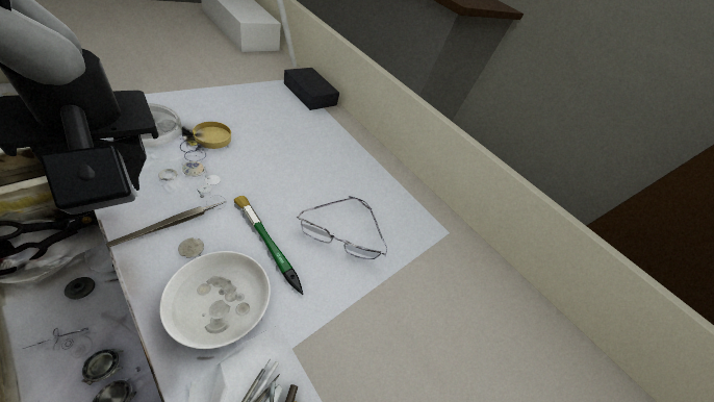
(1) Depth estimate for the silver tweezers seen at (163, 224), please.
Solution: Approximately 13.1 in
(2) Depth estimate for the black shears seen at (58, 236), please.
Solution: Approximately 17.0 in
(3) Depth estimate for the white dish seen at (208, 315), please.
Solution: Approximately 11.0 in
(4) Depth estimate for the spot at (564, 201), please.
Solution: Approximately 62.2 in
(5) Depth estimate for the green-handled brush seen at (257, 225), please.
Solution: Approximately 14.4 in
